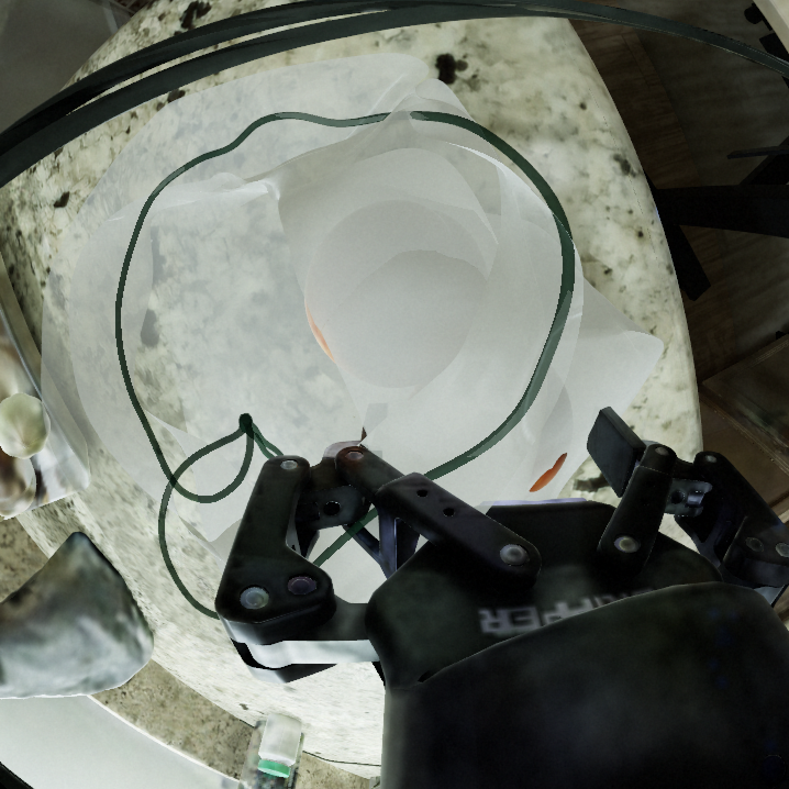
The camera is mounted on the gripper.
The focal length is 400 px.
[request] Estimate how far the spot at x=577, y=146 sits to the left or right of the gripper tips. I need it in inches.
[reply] right by 1.6 in
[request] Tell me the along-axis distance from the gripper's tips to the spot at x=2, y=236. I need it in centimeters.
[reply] roughly 3.5 cm
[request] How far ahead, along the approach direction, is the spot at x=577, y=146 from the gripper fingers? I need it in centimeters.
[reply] roughly 2.1 cm
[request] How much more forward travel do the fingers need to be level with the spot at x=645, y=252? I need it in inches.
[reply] roughly 0.8 in
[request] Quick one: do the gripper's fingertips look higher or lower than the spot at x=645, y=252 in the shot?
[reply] lower
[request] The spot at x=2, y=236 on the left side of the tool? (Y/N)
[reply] Y
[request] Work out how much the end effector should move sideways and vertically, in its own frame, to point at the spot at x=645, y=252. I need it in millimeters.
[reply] right by 80 mm; up by 74 mm
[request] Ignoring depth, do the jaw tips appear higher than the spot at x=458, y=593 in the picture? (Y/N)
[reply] Y
